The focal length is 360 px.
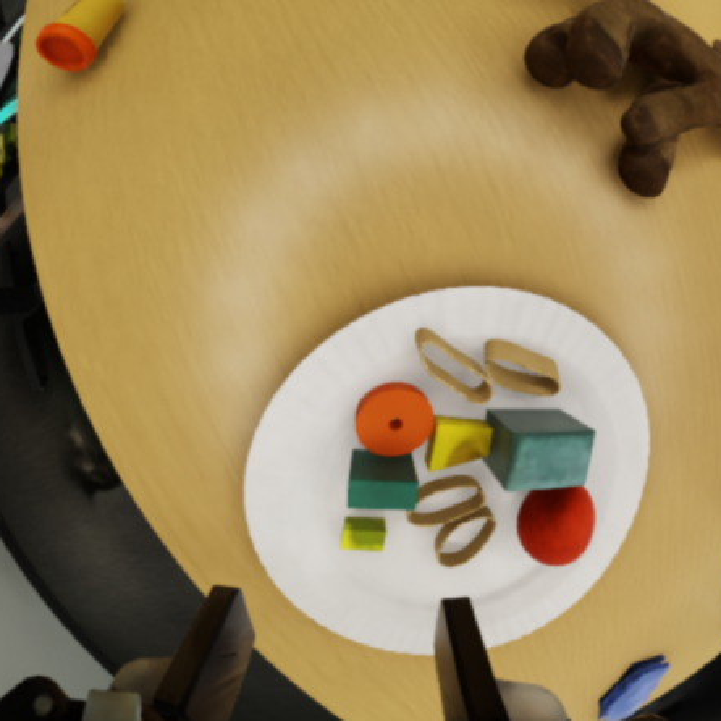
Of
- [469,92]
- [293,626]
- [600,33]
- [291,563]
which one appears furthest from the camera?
[293,626]

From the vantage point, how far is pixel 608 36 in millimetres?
83

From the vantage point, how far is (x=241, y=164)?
0.156 meters

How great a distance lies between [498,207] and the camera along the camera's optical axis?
0.503ft

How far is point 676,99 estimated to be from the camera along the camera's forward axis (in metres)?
0.094

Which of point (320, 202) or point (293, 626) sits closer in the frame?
point (320, 202)

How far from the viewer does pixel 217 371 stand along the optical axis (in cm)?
17.5

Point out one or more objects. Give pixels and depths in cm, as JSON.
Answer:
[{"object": "red egg-shaped toy", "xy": [547, 513], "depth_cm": 14.0}, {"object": "brown toy moose", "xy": [555, 63], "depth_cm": 11.1}, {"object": "rubber band", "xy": [521, 353], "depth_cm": 15.1}, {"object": "orange disc", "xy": [377, 413], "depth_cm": 15.6}, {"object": "dark green block", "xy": [392, 490], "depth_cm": 14.2}]

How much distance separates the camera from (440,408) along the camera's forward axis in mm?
170

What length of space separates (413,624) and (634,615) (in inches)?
8.48

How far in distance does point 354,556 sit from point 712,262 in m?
0.290

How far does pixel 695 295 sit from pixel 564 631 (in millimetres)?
266

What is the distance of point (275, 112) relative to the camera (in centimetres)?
15.0

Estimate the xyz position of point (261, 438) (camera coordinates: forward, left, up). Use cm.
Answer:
(16.0, 4.6, -3.6)

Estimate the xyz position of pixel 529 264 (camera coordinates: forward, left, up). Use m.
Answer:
(0.157, -0.081, 0.047)

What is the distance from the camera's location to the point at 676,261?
0.149 meters

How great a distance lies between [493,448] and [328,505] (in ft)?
0.296

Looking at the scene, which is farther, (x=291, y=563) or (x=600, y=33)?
(x=291, y=563)
